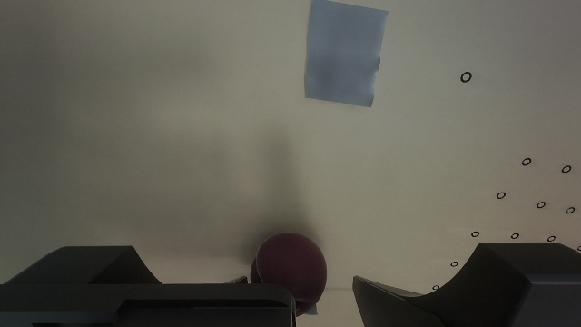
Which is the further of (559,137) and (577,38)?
(559,137)

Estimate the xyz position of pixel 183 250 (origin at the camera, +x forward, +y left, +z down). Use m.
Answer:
(0.172, 0.089, 0.073)

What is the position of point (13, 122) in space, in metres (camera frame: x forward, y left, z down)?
(0.130, 0.176, -0.026)

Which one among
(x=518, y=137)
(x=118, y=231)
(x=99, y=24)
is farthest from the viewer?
(x=118, y=231)

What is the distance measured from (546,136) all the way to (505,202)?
5.3 centimetres

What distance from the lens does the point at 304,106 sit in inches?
5.14

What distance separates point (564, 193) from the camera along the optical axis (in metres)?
0.158

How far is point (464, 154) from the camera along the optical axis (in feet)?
0.475

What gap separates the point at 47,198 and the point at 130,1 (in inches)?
5.98

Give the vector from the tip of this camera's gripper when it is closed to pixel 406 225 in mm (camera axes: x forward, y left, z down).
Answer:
(22, -87, -33)

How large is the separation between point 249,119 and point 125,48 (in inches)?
3.07

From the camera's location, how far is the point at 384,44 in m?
0.118

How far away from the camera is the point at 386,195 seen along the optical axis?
156 mm

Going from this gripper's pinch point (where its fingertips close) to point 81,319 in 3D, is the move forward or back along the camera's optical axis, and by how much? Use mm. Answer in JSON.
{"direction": "back", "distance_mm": 110}

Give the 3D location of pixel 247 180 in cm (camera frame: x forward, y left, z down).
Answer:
(14.9, 3.1, 1.2)

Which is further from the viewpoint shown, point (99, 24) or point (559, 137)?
point (559, 137)

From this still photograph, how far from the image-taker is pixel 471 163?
0.148 m

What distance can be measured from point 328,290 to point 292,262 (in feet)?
0.320

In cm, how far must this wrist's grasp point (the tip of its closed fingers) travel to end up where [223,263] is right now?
7.3

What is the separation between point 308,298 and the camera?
0.124 metres

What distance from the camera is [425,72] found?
0.408 ft

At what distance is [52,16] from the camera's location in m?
0.110

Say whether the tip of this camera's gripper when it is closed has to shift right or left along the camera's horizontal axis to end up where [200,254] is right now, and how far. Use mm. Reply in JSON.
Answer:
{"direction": "left", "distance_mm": 83}

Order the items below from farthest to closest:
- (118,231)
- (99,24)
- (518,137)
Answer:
(118,231), (518,137), (99,24)

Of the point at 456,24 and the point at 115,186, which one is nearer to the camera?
the point at 456,24

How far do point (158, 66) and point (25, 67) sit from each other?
0.076m

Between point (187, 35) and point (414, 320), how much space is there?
16.8cm
